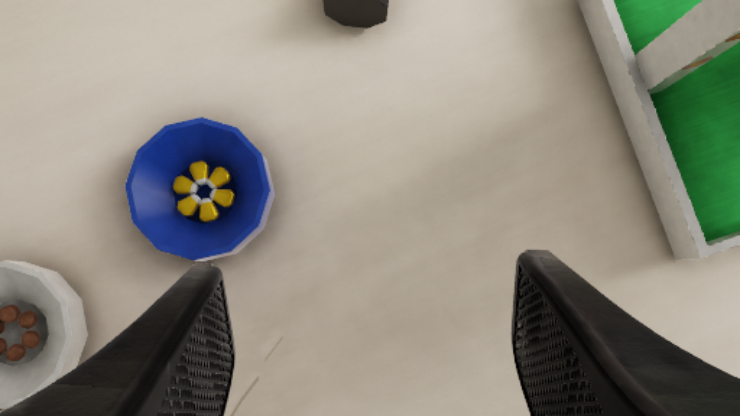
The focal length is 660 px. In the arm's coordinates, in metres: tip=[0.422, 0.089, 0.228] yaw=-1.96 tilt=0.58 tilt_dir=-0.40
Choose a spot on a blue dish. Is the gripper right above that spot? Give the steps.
Blue dish: at (190, 136)
Spot straight below the gripper: (364, 288)
Offset right in the picture ≈ -0.072 m
Offset up in the picture ≈ 0.065 m
Picture right, in the arm's axes = (cos(yaw), sin(yaw)) = (cos(-1.96), sin(-1.96)) = (-0.379, -0.925)
Picture up, in the arm's axes = (-sin(yaw), cos(yaw)) = (0.925, -0.379)
Move = offset right × picture right + offset up × picture up = -0.072 × (-0.379, -0.925) + 0.065 × (0.925, -0.379) = (0.087, 0.042) m
New position = tip + move = (0.422, 0.089) + (0.087, 0.042) = (0.509, 0.131) m
Length of the move = √(0.087² + 0.042²) = 0.097 m
Lined up (within 0.02 m)? 0.097 ≥ 0.02, so no
